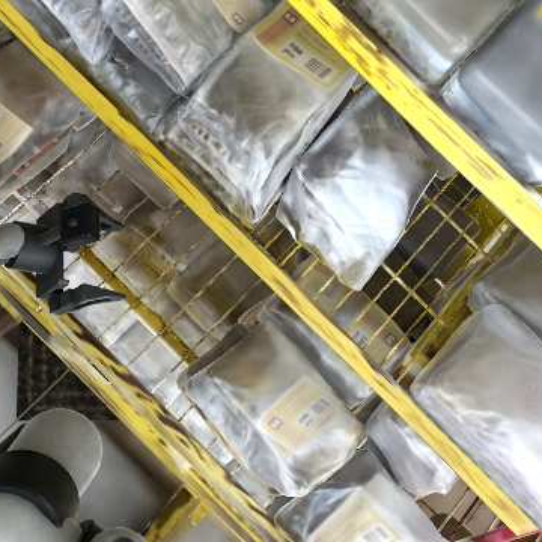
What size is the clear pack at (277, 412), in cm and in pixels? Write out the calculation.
Actual size ≈ 18.8 cm
Opposite edges: (227, 352), (329, 475)
Size in the image = √((329 - 227)² + (475 - 352)²) = 160 px
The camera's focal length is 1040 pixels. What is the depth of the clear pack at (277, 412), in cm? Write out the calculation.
Depth = focal length × actual size / size in the image = 1040 × 18.8 / 160 = 122.2 cm
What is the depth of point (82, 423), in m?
0.992
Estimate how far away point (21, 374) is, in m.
2.182
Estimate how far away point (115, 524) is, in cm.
212.6
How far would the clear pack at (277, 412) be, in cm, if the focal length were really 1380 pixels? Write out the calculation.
Depth = focal length × actual size / size in the image = 1380 × 18.8 / 160 = 162.2 cm
